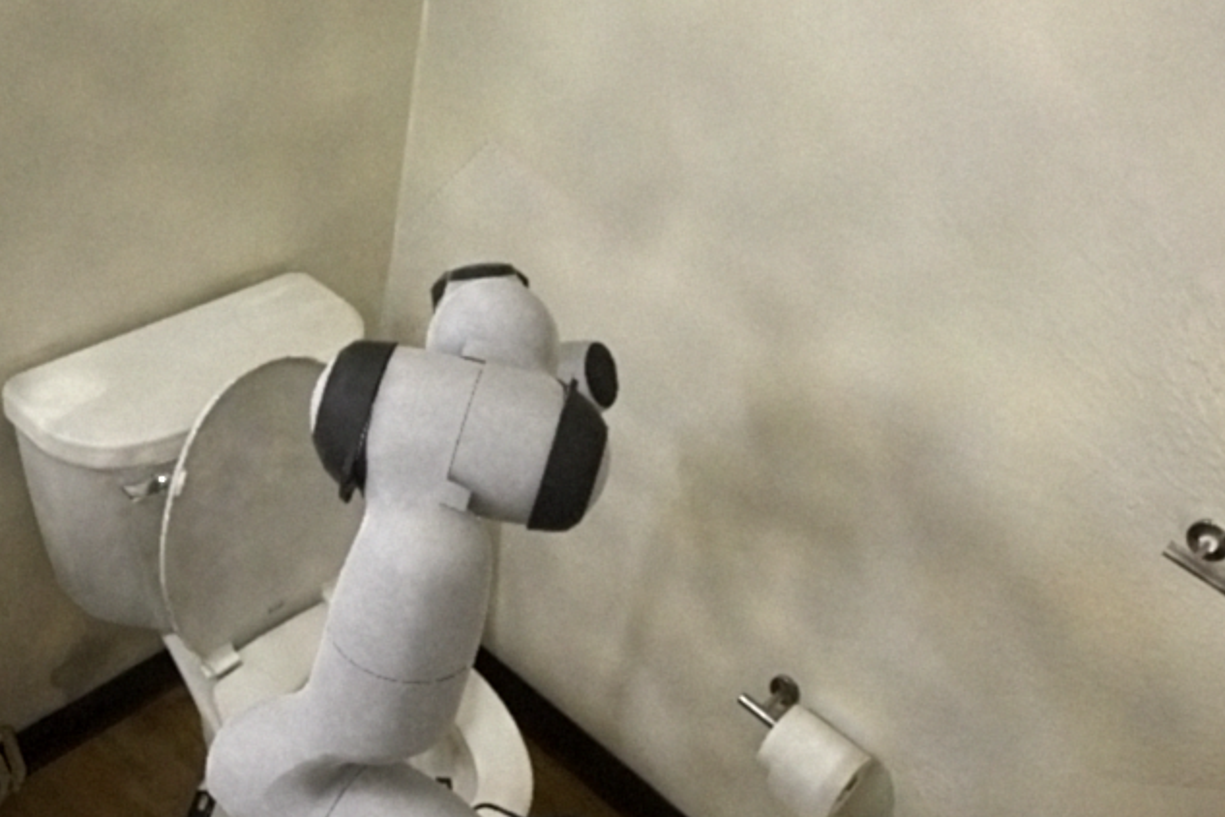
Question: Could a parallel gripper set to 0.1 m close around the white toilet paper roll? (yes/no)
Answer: No.

